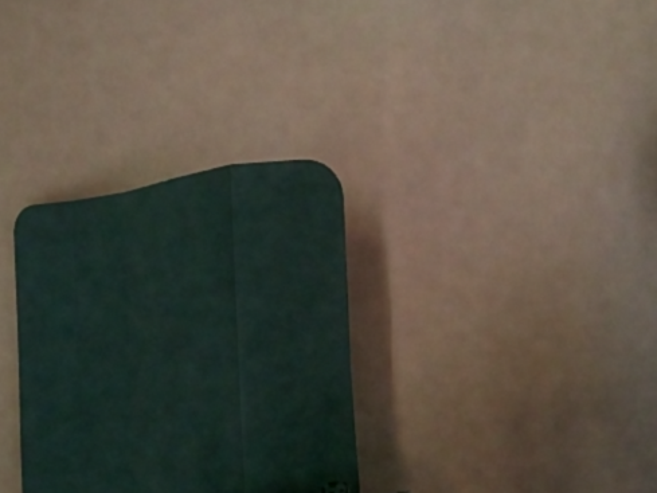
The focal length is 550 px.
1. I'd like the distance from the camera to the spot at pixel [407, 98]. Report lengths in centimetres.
around 23.3 centimetres
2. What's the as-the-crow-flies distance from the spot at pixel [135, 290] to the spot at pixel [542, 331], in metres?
around 0.163 metres
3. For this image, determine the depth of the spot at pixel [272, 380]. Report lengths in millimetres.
around 162 millimetres
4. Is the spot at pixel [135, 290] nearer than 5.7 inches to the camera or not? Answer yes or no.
no
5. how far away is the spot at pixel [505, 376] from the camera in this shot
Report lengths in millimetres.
around 229 millimetres
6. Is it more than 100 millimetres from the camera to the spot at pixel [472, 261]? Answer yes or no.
yes
